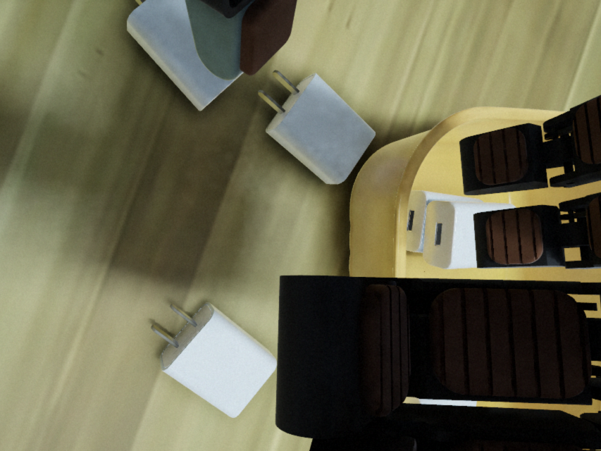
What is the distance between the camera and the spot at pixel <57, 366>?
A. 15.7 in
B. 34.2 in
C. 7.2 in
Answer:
C
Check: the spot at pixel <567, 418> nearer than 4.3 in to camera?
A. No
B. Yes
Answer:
B
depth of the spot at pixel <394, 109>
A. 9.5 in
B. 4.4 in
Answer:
A
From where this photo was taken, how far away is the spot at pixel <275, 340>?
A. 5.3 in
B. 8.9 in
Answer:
B
